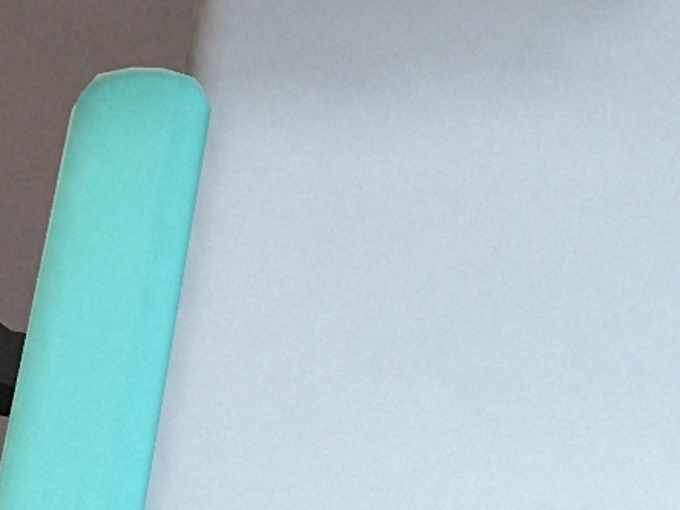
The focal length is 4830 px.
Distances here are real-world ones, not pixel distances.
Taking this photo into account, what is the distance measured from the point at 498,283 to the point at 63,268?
0.119 feet

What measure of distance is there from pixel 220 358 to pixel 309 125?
0.03m

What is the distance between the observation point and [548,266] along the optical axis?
404 millimetres

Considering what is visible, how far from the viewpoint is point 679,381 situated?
1.290ft

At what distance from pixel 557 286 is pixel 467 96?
26mm

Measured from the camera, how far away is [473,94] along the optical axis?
1.384 ft

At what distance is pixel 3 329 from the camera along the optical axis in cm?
47.2

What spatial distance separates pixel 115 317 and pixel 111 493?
0.02 metres

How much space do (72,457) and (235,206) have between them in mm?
35

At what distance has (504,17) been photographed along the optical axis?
43.0 centimetres

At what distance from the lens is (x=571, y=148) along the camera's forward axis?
0.42 meters

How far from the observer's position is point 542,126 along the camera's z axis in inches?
16.47

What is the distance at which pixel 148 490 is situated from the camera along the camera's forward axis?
1.261 feet

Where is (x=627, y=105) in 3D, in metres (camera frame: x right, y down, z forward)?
(0.025, -0.013, 0.420)

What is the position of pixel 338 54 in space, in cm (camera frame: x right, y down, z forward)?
(0.0, -1.8, 42.6)

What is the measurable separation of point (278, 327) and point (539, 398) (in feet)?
0.08

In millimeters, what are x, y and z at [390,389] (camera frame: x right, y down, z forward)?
(4, 11, 393)

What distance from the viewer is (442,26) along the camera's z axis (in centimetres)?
42.9
